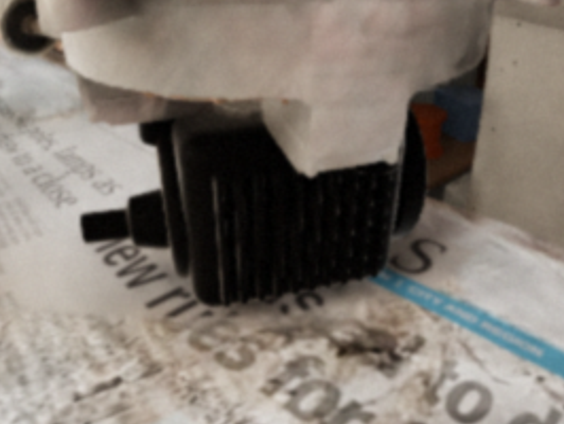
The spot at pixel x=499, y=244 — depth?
Approximately 10.9 cm
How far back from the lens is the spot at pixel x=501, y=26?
Approximately 51.1 cm
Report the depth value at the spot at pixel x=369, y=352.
Approximately 8.4 cm
